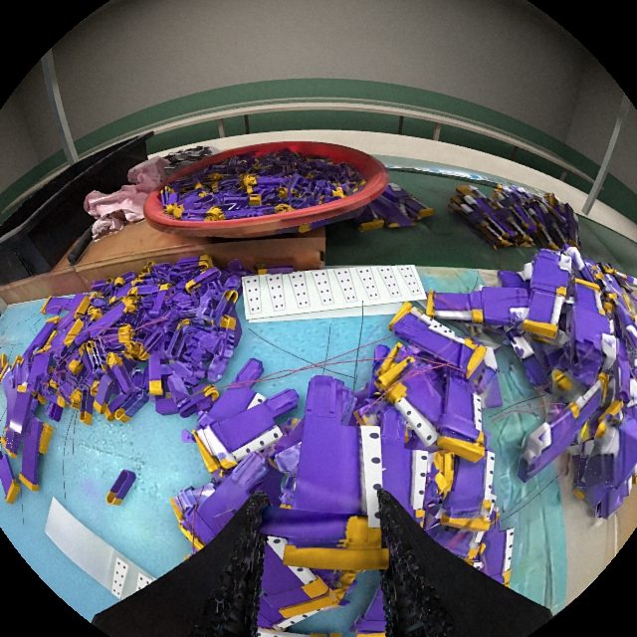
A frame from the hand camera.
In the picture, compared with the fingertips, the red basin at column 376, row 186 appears higher.
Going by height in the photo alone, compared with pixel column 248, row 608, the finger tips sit higher.
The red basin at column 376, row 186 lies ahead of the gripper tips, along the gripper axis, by 210 millimetres.
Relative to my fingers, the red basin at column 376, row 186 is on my right.
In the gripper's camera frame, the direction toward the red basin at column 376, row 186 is up.
